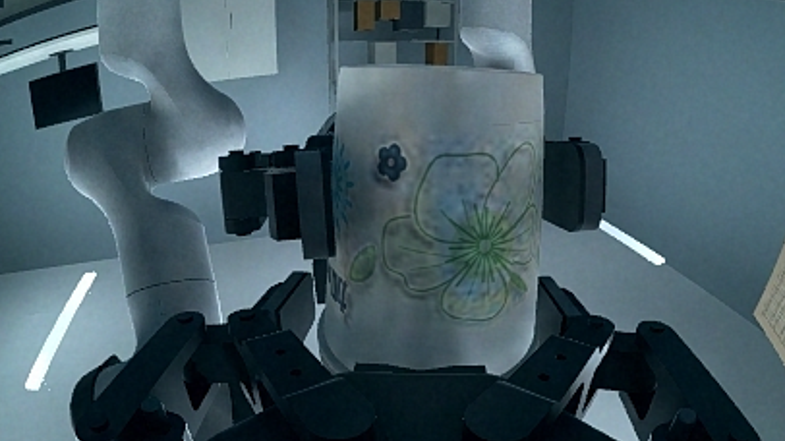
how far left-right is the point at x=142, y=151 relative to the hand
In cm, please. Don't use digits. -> Left: thirty-two centimetres
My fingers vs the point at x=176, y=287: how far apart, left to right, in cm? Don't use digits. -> Left: twenty-five centimetres
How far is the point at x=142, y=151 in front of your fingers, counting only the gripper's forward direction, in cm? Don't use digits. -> Twenty-two centimetres
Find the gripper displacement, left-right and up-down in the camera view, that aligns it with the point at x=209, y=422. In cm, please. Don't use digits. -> Left: sixteen centimetres and down: fourteen centimetres
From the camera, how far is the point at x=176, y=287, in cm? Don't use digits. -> Thirty-three centimetres
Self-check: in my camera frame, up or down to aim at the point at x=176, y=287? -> Down
